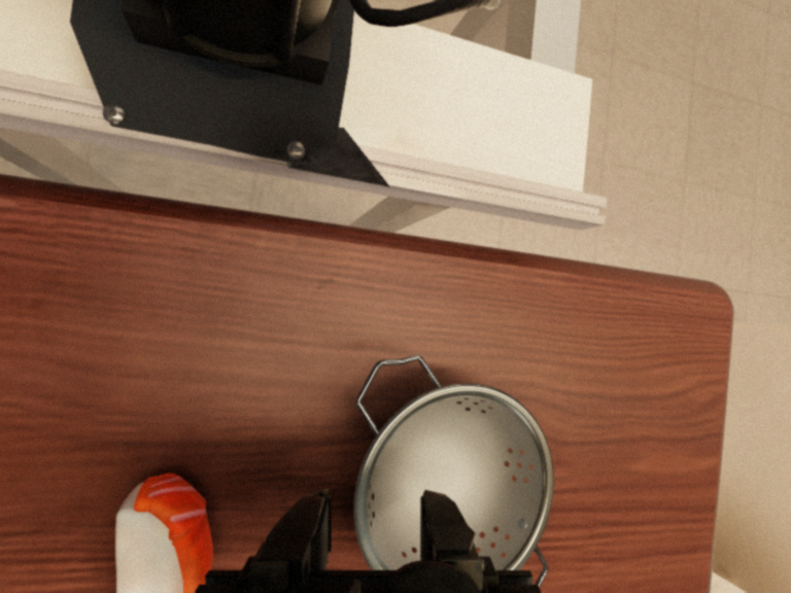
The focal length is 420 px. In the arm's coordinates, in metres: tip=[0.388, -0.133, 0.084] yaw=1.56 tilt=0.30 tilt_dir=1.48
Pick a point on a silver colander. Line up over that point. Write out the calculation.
Silver colander: at (452, 460)
Going straight down, the gripper lands at: (367, 506)
Offset right in the image ≈ 0.051 m
Offset up in the image ≈ 0.006 m
Image right, in the arm's axes = (cos(yaw), sin(yaw)) = (cos(1.56), sin(1.56)) = (0.011, 1.000)
Image up, in the arm's axes = (-sin(yaw), cos(yaw)) = (-1.000, 0.011)
Move = offset right × image right + offset up × image up = 0.051 × (0.011, 1.000) + 0.006 × (-1.000, 0.011) = (-0.005, 0.051) m
Target = tip + move = (0.388, -0.133) + (-0.005, 0.051) = (0.383, -0.082) m
Distance to move = √((-0.005)² + 0.051²) = 0.051 m
Lined up before the move (within 0.02 m)? 0.051 ≥ 0.02, so no
